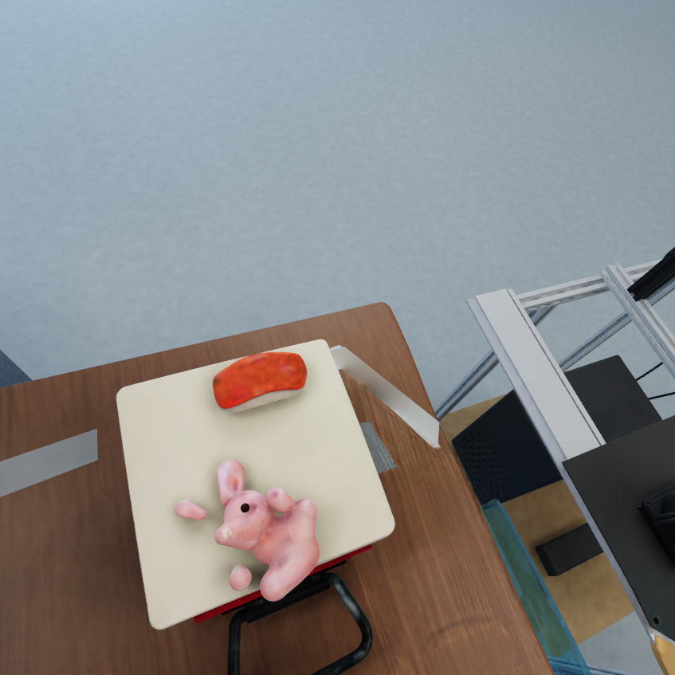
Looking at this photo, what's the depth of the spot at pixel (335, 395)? 33.6 cm
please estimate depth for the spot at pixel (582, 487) 42.6 cm
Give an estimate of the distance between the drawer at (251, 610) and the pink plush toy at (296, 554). 8.9 cm
